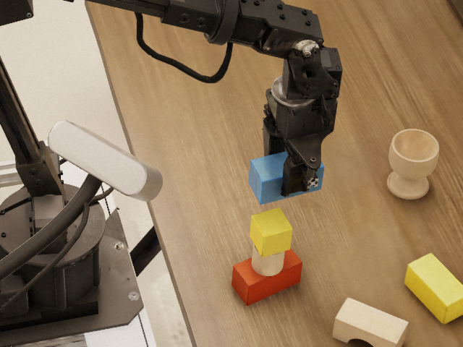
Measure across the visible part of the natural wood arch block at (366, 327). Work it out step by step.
Actual size ~ 6.7 cm
Opposite edges: (336, 315), (403, 343)
Size in pixels = sqrt((403 - 336)**2 + (343 - 315)**2) = 73 px
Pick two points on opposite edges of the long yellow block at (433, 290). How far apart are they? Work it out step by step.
Actual size ~ 3.9 cm
Opposite edges: (422, 302), (452, 274)
Size in pixels = sqrt((452 - 422)**2 + (302 - 274)**2) = 41 px
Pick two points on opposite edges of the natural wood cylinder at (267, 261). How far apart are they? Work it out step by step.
Actual size ~ 3.0 cm
Opposite edges: (251, 257), (282, 265)
Size in pixels = sqrt((282 - 251)**2 + (265 - 257)**2) = 32 px
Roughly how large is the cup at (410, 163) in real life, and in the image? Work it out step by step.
Actual size ~ 7.2 cm
Opposite edges: (402, 198), (419, 129)
Size in pixels = sqrt((419 - 402)**2 + (198 - 129)**2) = 71 px
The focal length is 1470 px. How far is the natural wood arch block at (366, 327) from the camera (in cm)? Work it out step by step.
Distance from the camera = focal length * actual size / size in pixels = 1470 * 6.7 / 73 = 134.9 cm
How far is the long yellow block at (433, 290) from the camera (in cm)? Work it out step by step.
Distance from the camera = focal length * actual size / size in pixels = 1470 * 3.9 / 41 = 139.8 cm
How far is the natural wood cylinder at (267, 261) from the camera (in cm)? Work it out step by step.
Distance from the camera = focal length * actual size / size in pixels = 1470 * 3.0 / 32 = 137.8 cm
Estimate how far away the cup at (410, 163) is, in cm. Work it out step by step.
Distance from the camera = focal length * actual size / size in pixels = 1470 * 7.2 / 71 = 149.1 cm
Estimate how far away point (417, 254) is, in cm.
144.1
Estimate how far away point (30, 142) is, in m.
1.248
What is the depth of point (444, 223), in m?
1.472
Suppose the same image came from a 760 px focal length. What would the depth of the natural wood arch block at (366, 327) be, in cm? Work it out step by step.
Distance from the camera = focal length * actual size / size in pixels = 760 * 6.7 / 73 = 69.8 cm
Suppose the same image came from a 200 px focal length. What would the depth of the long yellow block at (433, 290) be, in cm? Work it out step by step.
Distance from the camera = focal length * actual size / size in pixels = 200 * 3.9 / 41 = 19.0 cm
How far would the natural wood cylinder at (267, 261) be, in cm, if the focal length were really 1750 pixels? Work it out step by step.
Distance from the camera = focal length * actual size / size in pixels = 1750 * 3.0 / 32 = 164.1 cm
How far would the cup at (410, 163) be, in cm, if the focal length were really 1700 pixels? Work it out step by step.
Distance from the camera = focal length * actual size / size in pixels = 1700 * 7.2 / 71 = 172.4 cm
